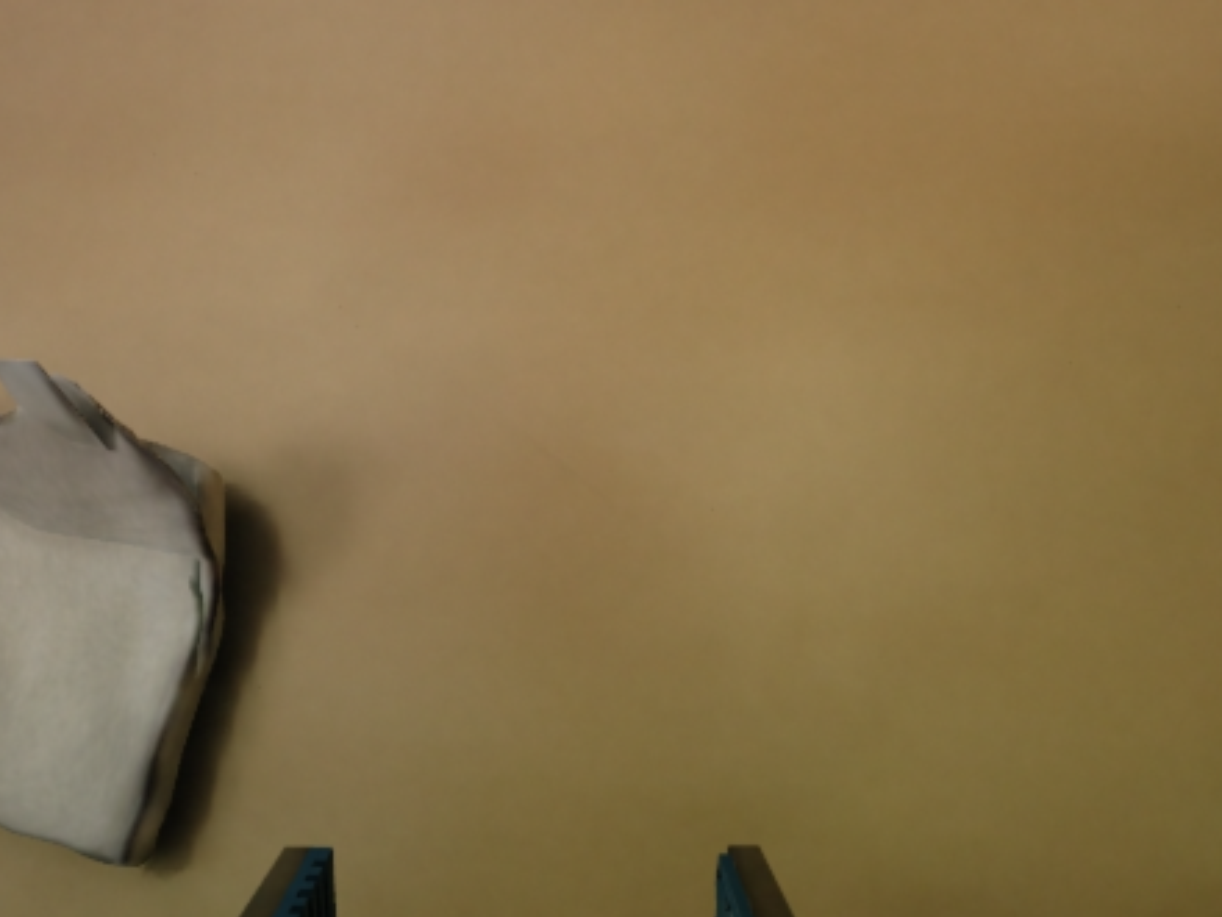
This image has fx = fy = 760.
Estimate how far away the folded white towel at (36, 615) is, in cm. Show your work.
Physical size ≈ 15.6 cm
Edge pixels: (36, 361), (36, 838)
Size in the image = 838 − 361 = 477 px
Distance = focal length × physical size ÷ size in the image = 760 × 15.6 ÷ 477 = 24.9 cm
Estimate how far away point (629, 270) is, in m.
0.274
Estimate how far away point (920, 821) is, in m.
0.228
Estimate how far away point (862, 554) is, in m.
0.244
